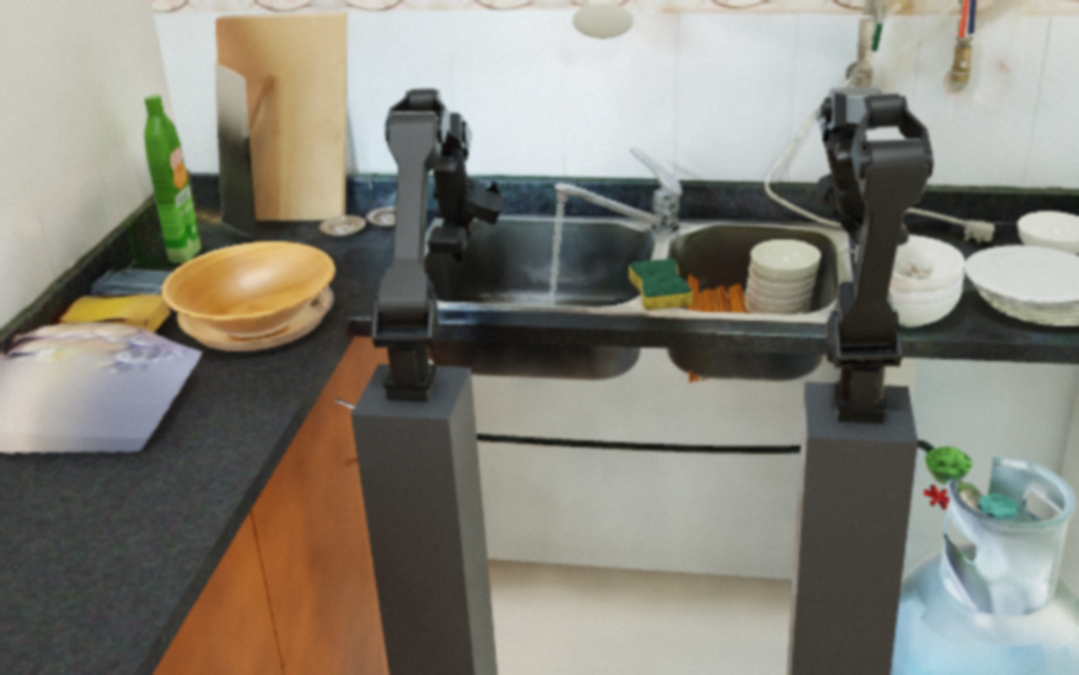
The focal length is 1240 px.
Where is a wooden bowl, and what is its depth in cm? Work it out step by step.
Position in the image: (221, 299)
Edge pixels: (165, 303), (331, 279)
Size in the image = √((331 − 165)² + (303 − 279)²) = 168 px
Physical size ≈ 24.7 cm
Depth = focal length × physical size ÷ size in the image = 1240 × 24.7 ÷ 168 = 182.3 cm
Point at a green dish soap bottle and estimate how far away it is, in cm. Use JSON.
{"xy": [176, 176], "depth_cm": 211.9}
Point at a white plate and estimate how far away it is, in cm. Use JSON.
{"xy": [1017, 280], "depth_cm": 185.9}
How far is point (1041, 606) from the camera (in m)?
1.763
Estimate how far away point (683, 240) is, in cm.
220.7
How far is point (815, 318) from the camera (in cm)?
189.2
